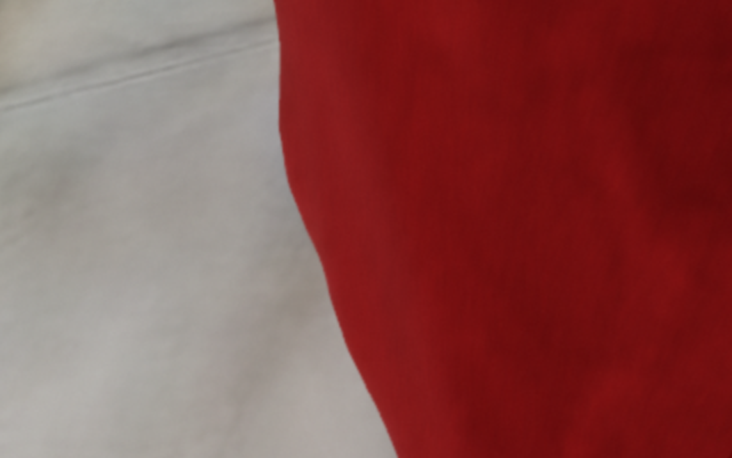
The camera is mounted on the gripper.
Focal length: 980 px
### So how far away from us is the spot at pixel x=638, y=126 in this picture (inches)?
approximately 4.9in

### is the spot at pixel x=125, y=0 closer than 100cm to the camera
yep

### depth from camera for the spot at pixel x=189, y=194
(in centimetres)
approximately 39.7cm

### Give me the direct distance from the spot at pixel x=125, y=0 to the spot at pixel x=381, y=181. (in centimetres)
approximately 36.0cm

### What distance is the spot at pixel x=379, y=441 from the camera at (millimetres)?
approximately 296mm

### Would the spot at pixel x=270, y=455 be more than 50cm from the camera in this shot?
nope

